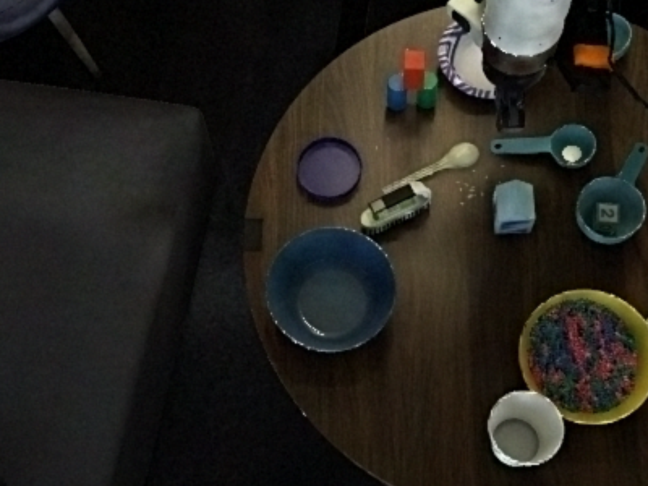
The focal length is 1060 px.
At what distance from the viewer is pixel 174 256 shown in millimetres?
2308

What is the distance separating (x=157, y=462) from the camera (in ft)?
8.122

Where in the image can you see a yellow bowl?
(639, 328)

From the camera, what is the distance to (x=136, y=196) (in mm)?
2298

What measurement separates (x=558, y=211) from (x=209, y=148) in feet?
3.857

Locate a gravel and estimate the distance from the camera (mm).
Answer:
[603,362], 1381 mm

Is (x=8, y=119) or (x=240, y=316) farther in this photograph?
(x=240, y=316)

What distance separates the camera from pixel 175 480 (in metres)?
2.460

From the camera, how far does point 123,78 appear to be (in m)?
2.829

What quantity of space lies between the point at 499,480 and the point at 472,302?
24.1cm

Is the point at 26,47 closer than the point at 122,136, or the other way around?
the point at 122,136

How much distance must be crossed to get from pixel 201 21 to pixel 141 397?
3.712 ft

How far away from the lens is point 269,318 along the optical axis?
57.59 inches

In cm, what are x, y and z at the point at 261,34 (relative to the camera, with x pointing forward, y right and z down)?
(285.4, -16.9, -56.3)

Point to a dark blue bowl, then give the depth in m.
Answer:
[331,294], 1.468 m

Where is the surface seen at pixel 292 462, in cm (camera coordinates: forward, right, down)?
(246.1, -7.3, 50.9)

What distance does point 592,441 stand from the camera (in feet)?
4.541

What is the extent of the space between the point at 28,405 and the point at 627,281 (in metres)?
1.264

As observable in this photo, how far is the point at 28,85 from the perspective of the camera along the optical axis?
2413 mm

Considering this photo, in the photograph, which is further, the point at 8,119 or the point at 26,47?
the point at 26,47

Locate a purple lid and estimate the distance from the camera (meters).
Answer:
(328, 180), 1.524 meters
